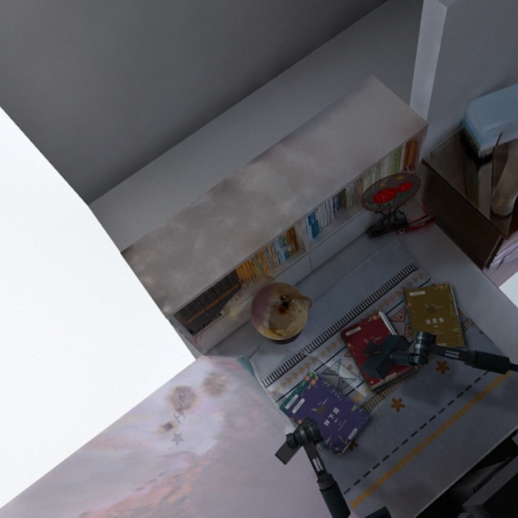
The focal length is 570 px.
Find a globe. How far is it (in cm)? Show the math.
Position in the image: (276, 316)
Endpoints: (255, 294), (303, 326)
Size in pixels = √((303 - 255)² + (326 - 294)²) = 58 px
True size ≈ 19.0 cm
Distance from the camera = focal length · true size / size in pixels = 570 · 19.0 / 58 = 186.7 cm
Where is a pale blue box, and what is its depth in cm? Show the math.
Position in the image: (492, 119)
Endpoints: (491, 93), (509, 141)
Size in pixels = √((509 - 491)² + (141 - 93)²) = 51 px
True size ≈ 18.1 cm
Distance from the camera = focal length · true size / size in pixels = 570 · 18.1 / 51 = 202.3 cm
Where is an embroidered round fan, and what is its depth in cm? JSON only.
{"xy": [392, 187], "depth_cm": 191.1}
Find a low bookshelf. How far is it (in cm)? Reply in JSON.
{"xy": [234, 322], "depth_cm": 203.7}
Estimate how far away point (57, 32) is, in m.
2.373
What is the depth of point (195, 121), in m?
3.311
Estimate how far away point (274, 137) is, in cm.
329.4
